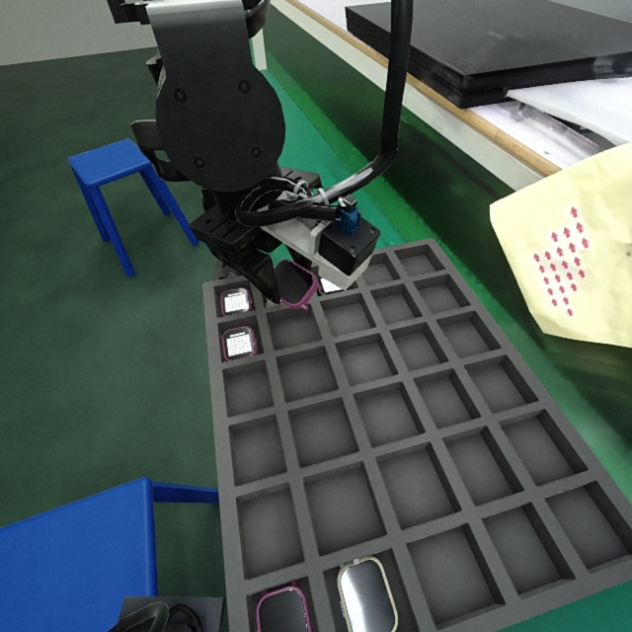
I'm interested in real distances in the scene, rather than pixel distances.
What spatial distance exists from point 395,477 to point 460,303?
0.251 metres

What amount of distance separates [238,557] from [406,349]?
0.282 metres

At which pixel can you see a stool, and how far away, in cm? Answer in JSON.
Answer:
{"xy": [90, 167], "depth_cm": 143.1}

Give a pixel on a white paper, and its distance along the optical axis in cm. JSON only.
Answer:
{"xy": [592, 111], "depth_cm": 35.3}

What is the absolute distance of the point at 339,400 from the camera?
37.9 cm

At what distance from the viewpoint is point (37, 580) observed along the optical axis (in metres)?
0.579

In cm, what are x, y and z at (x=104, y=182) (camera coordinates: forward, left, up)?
(139.0, 85.7, 54.2)

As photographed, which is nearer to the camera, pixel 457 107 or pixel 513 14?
pixel 457 107

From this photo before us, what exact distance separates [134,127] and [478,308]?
0.418 m

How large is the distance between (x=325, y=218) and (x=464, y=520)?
0.925 feet

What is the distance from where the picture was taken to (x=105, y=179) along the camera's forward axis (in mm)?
1387

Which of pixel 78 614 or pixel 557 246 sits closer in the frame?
pixel 557 246

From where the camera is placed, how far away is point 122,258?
1.595 metres

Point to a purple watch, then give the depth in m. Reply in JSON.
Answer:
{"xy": [293, 285], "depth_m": 0.343}

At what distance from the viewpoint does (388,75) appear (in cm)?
15.8

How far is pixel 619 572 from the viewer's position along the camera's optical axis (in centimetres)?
27.4

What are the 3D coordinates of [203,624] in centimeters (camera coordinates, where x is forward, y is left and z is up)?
(31.4, 10.2, -28.2)

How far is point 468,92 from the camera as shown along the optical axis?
0.411m

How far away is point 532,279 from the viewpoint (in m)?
0.362

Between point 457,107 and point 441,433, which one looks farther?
point 457,107
